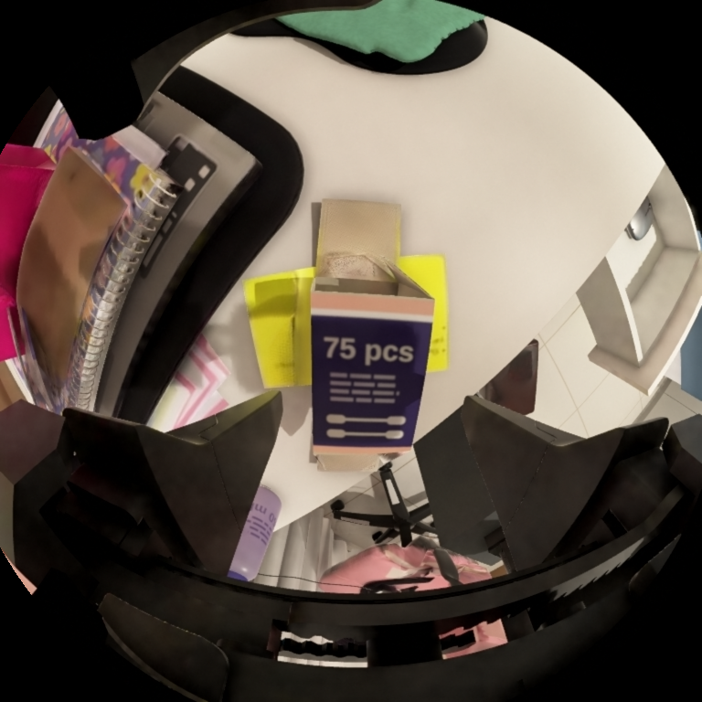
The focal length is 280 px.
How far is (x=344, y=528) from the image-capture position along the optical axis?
1273 millimetres

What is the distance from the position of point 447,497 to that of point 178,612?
1.158 ft

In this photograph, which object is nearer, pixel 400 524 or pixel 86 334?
pixel 86 334

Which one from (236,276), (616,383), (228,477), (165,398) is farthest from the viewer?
(616,383)

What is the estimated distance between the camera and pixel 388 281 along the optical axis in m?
0.162

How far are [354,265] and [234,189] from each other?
0.274 ft

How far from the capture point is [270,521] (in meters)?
0.193

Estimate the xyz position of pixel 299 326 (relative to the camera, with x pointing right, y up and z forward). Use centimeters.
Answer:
(-3.3, 1.5, 17.3)

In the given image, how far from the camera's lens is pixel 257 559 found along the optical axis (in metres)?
0.157

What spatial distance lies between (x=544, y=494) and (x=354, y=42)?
24.0 centimetres

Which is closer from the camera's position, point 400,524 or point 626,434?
point 626,434

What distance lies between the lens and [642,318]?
263 mm

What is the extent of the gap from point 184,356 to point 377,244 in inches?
6.02

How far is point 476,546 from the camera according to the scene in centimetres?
26.0

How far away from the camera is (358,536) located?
50.85 inches

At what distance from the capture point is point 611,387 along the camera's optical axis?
992 mm

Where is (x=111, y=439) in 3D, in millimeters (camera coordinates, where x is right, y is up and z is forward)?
(-44, -16, 36)
